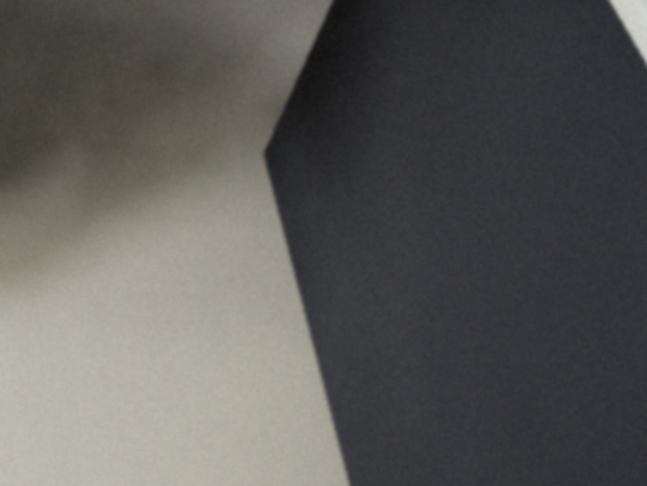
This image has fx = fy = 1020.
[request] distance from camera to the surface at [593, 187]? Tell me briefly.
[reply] 1.33 m, roughly.
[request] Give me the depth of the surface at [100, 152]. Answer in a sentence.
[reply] That's 2.30 m.
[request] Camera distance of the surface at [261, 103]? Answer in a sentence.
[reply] The depth is 2.57 m.
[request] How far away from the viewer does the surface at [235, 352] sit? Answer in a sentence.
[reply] The camera is 2.11 m from the surface at [235, 352].
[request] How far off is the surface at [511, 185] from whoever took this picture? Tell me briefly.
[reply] Approximately 1.50 m.
